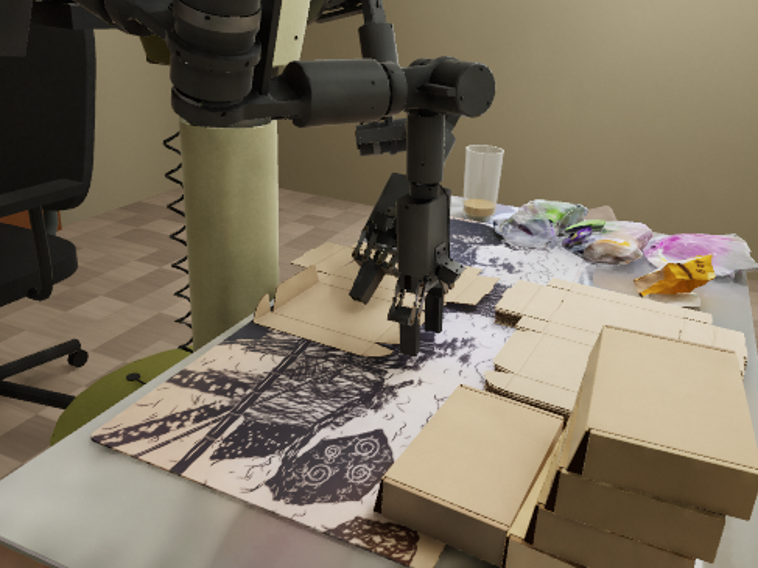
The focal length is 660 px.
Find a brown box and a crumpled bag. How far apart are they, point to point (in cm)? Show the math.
Brown box: pixel (680, 400), depth ~ 54.5 cm
Crumpled bag: pixel (547, 218), depth ~ 131.6 cm
Offset in the image plane ~ 16.6 cm
Depth offset = 131.6 - 54.5 = 77.1 cm
Total distance = sqrt(offset in the image plane**2 + depth offset**2) = sqrt(16.6**2 + 77.1**2) = 78.9 cm
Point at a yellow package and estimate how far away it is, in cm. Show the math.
Location: (698, 269)
Edge pixels: (637, 289), (712, 268)
Size in pixels = sqrt((712 - 637)**2 + (289 - 268)**2) = 78 px
Actual size ~ 12.8 cm
Depth = focal length * actual size / size in pixels = 660 * 12.8 / 78 = 108.3 cm
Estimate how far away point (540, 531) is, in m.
0.540
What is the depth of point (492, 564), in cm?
57.7
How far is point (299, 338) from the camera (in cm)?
91.9
